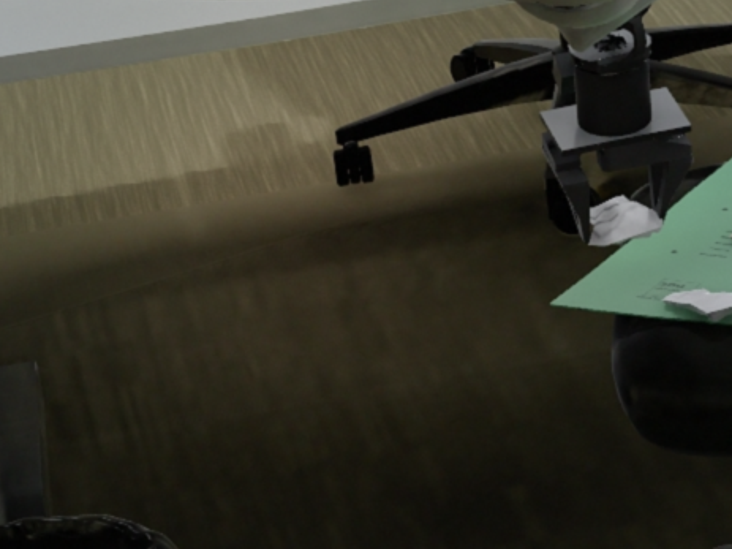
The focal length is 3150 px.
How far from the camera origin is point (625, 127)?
2.390 meters

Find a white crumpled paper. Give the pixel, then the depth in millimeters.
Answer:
(620, 212), 2463 millimeters

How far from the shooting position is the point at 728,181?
2.716 meters

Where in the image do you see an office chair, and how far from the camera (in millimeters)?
(513, 78), 4401 millimeters

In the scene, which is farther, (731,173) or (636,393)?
(731,173)

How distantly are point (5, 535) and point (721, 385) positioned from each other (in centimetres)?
78.0

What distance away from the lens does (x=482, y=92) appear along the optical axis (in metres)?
4.407

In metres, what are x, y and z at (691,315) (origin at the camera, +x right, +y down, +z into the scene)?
(0.254, 0.032, 2.456)

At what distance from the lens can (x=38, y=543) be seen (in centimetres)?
284.4

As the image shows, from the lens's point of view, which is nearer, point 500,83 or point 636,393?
point 636,393

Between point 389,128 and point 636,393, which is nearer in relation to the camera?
point 636,393

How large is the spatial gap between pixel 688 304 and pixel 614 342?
7.9 cm

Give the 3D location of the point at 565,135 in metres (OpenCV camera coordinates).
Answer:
(0.152, -0.106, 2.403)

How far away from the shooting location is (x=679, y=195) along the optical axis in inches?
107.75

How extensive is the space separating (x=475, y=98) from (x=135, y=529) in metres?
1.707

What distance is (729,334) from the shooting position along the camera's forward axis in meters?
2.427

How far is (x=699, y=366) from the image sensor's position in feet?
7.802

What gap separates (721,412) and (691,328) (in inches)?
4.78

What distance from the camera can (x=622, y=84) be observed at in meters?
2.371

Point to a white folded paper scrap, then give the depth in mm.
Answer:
(713, 307), 2430 mm
